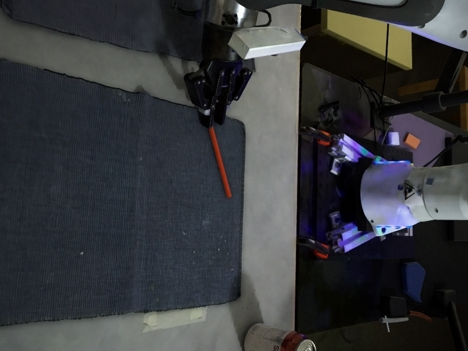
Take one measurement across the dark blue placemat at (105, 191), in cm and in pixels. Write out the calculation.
True size ~ 33.2 cm
Edges: (102, 317), (109, 86)
Size in pixels = sqrt((109 - 102)**2 + (317 - 86)**2) = 231 px
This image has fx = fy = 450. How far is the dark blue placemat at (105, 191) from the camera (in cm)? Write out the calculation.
Depth = focal length * true size / size in pixels = 450 * 33.2 / 231 = 64.7 cm
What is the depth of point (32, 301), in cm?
56.8
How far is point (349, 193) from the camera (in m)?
1.08
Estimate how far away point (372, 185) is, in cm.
98.3
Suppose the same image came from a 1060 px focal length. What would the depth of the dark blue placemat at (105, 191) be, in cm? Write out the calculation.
Depth = focal length * true size / size in pixels = 1060 * 33.2 / 231 = 152.3 cm
